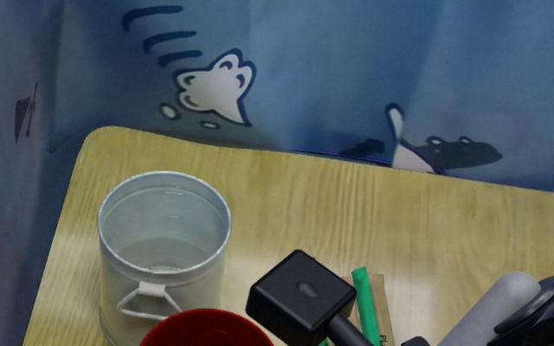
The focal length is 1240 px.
the camera and the tan straw at (x=381, y=297) more than 2000 mm apart? Answer in JSON.
=> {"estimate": false}
Tell me how far into the scene the spot at pixel (x=515, y=313) sits, measured from the camera. In mm, please. Answer in JSON.
=> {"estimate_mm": 564}
Which is the closer of the two, the spot at pixel (x=162, y=317) or the spot at pixel (x=478, y=190)? Answer in JSON.
=> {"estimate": "spot at pixel (x=162, y=317)"}
What is the distance between the camera and the spot at pixel (x=100, y=210)? In mm, please. Answer in JSON.
=> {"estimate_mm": 891}
Is distance camera to the spot at pixel (x=282, y=156) smaller than 500 mm? Answer in JSON.
=> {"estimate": false}
From where this photo was taken, how far away is the spot at pixel (x=88, y=144)? In mm, please. Answer in JSON.
=> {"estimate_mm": 1092}
